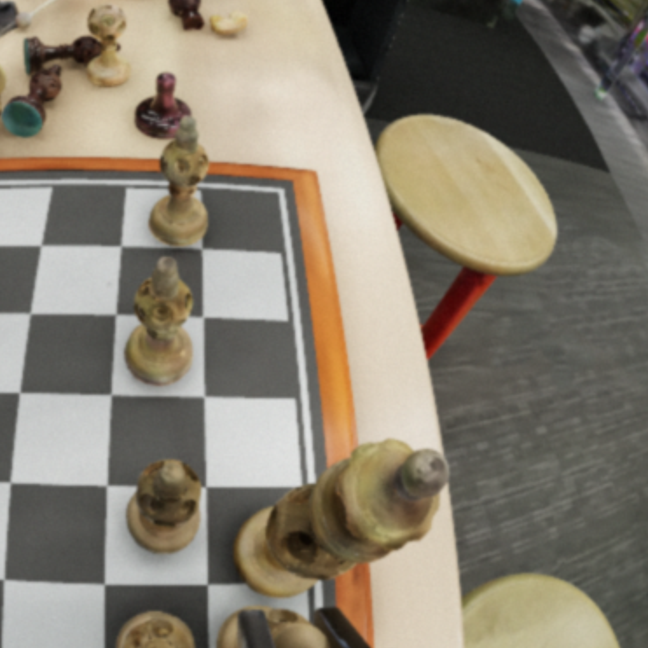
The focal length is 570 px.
Q: How far off is the spot at (x=547, y=329) from whoever took this picture? Answer in cm.
A: 175cm
Q: Pick the nearer of the spot at (x=35, y=95) and the spot at (x=313, y=390).
A: the spot at (x=313, y=390)
Q: Order the spot at (x=624, y=474) and the spot at (x=514, y=563) by distance to the camera: which is closest?
A: the spot at (x=514, y=563)
Q: please estimate depth for the spot at (x=530, y=343)
Answer in cm.
A: 170cm
